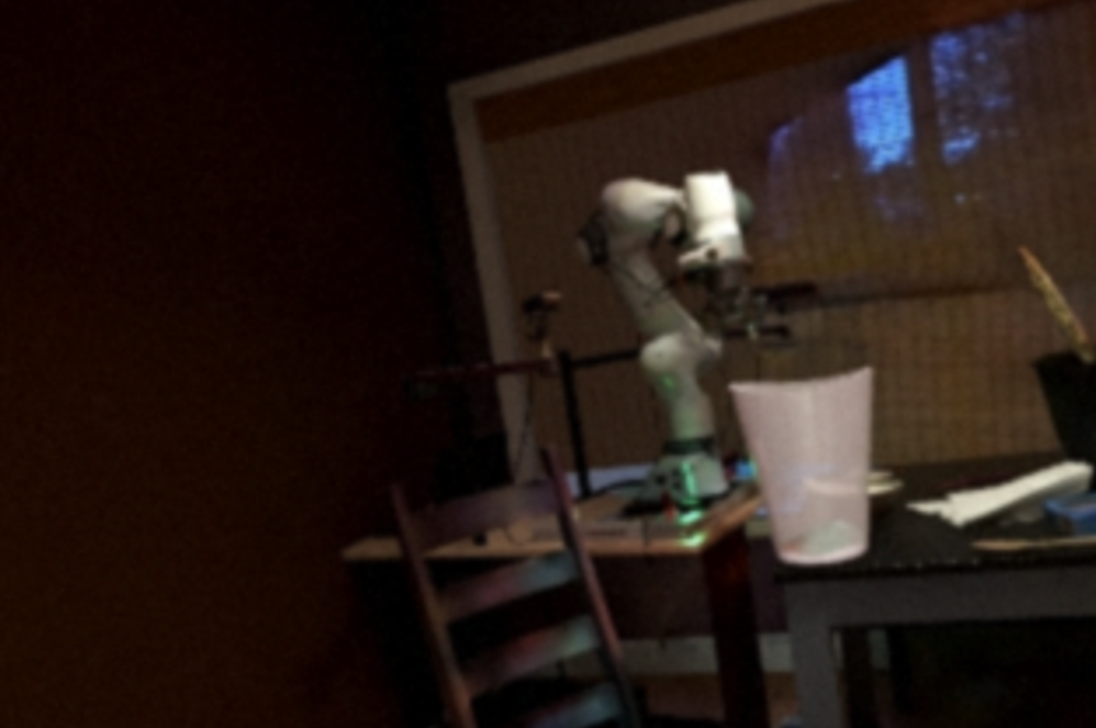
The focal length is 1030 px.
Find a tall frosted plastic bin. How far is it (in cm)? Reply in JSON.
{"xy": [824, 523], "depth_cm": 182.3}
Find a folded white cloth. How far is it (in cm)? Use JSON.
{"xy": [968, 516], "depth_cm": 188.9}
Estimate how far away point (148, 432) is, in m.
2.147
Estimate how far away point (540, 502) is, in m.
1.827
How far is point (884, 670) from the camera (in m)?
3.270
